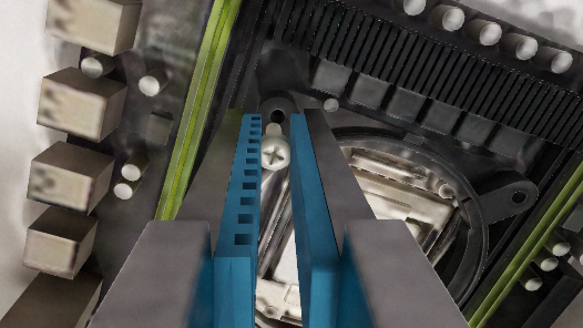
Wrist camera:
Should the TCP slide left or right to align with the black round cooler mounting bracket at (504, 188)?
The lateral correction needed for the black round cooler mounting bracket at (504, 188) is to the right.
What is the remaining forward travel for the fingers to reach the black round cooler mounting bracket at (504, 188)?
The remaining forward travel before the fingers are even with the black round cooler mounting bracket at (504, 188) is 2.1 cm.
